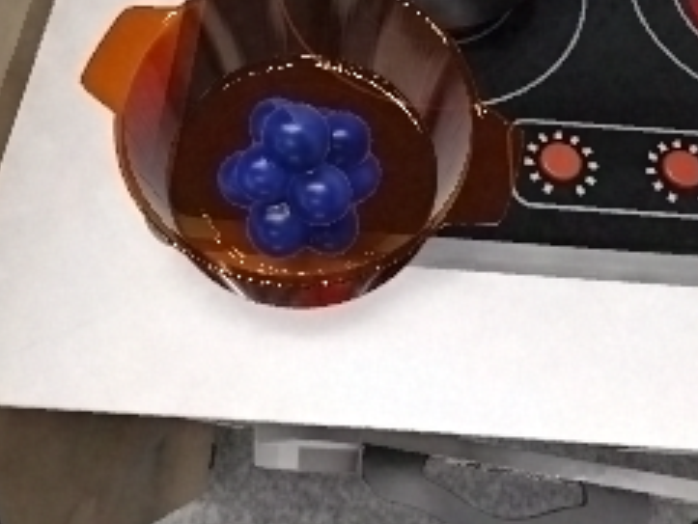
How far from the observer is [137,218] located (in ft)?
0.56

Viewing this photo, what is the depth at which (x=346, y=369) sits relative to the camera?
0.16 meters

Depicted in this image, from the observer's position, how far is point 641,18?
0.19 meters

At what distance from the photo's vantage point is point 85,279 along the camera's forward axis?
0.541 feet

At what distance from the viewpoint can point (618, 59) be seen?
0.19 m

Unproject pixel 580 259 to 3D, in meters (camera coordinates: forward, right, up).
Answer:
(0.169, 0.064, 0.004)

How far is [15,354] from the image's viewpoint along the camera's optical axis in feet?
0.52

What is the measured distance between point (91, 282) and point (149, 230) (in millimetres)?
21

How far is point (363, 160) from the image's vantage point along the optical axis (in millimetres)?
155

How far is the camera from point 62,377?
158mm

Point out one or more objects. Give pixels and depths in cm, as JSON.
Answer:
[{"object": "blue toy grapes", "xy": [308, 204], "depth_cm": 14.3}]

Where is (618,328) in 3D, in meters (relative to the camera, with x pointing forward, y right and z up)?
(0.169, 0.074, -0.015)
